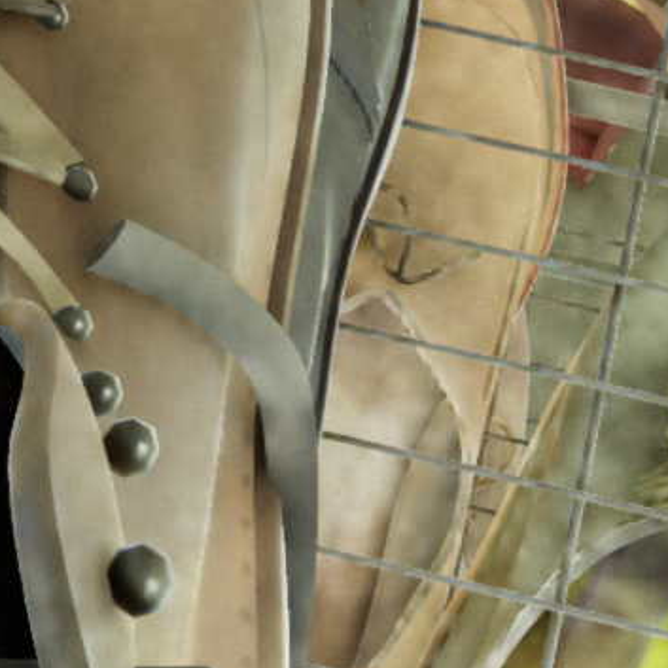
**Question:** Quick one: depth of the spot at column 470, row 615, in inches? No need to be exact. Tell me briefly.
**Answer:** Somewhere near 22 in.

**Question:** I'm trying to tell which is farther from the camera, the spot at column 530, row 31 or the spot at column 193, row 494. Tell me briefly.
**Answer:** The spot at column 530, row 31 sits farther back.

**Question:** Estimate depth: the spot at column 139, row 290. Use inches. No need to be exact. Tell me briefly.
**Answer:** It's 7 in away.

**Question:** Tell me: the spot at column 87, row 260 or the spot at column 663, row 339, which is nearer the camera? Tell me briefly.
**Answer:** the spot at column 87, row 260

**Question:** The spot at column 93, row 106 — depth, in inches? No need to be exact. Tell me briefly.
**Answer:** It's roughly 8 in from the lens.

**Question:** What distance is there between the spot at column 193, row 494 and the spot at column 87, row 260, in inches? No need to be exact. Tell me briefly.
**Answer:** 1 in or so.

